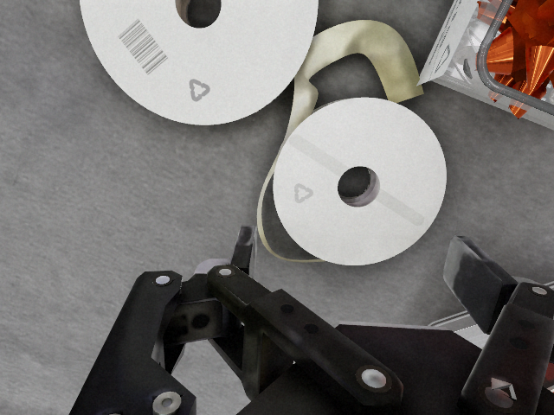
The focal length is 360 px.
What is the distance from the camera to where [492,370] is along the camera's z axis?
0.08 metres

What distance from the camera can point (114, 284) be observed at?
211mm

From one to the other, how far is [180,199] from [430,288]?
0.15 metres

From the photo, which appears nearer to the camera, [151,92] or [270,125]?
[151,92]

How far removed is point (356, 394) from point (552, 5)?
134 millimetres

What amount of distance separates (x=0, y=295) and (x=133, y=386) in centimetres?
19.9

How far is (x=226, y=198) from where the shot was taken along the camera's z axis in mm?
195

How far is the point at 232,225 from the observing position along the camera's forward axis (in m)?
0.20

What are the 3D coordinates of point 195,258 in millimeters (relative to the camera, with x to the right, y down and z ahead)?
(-47, 29, 205)

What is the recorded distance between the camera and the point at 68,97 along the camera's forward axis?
180mm

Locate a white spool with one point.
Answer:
(387,129)

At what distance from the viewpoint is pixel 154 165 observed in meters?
0.19

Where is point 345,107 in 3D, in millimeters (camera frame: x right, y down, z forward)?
(31, -45, 162)

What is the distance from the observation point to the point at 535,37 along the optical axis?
0.13 m

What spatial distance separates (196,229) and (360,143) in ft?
0.33

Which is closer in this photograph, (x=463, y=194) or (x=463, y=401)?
(x=463, y=401)

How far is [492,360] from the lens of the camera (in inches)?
3.10

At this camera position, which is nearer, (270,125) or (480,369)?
(480,369)
